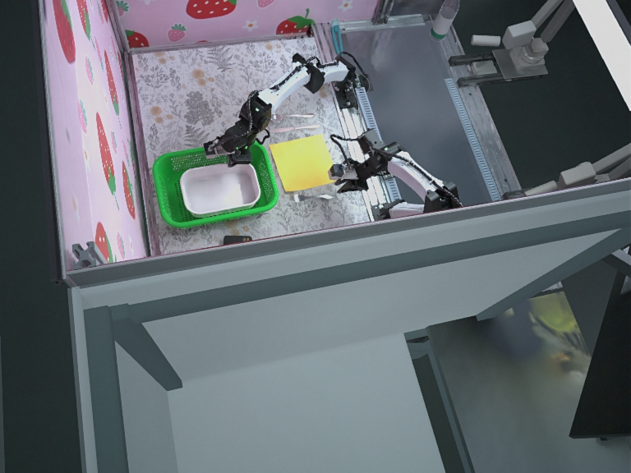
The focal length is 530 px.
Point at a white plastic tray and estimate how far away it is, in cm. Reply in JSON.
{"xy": [208, 182], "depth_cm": 179.1}
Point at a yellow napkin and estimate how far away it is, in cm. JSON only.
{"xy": [308, 169], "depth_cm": 187.6}
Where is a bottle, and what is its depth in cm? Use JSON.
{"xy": [444, 20], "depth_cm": 206.9}
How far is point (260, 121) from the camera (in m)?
1.56
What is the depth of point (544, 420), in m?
1.65
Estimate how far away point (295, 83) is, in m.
1.61
